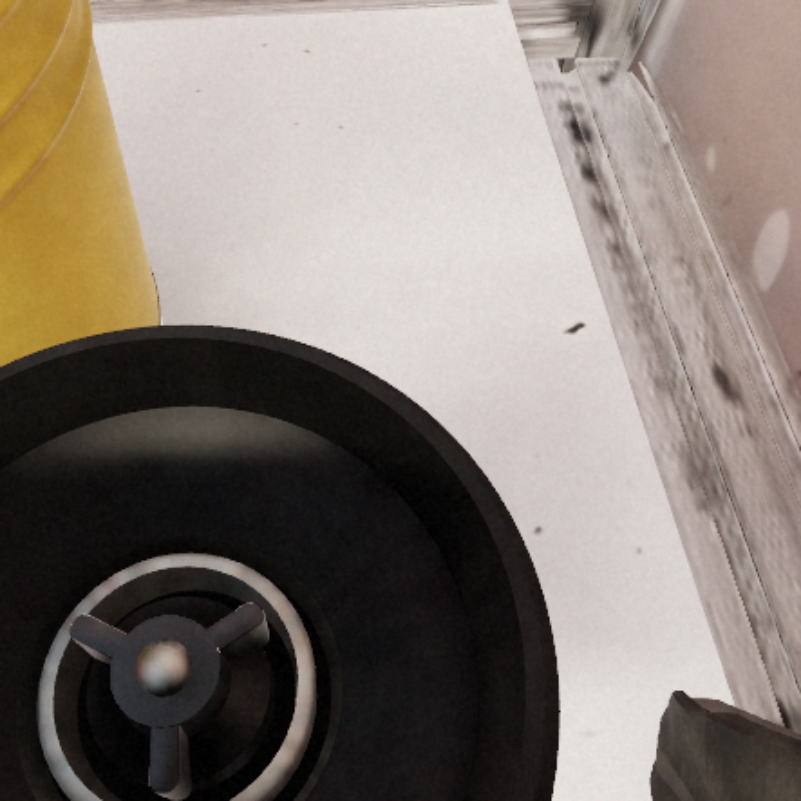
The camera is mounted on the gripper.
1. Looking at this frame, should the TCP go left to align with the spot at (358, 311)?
No.
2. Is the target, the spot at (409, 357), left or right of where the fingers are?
That's right.
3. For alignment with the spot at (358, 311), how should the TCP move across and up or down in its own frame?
It's 1.7 cm right and 3.0 cm up in the gripper's frame.
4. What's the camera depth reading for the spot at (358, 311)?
Roughly 23.5 cm.
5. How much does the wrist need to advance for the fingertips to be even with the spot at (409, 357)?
Roughly 15.2 cm ahead of the tips.
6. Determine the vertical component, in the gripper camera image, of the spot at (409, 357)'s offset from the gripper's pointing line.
It's 1.8 cm up.
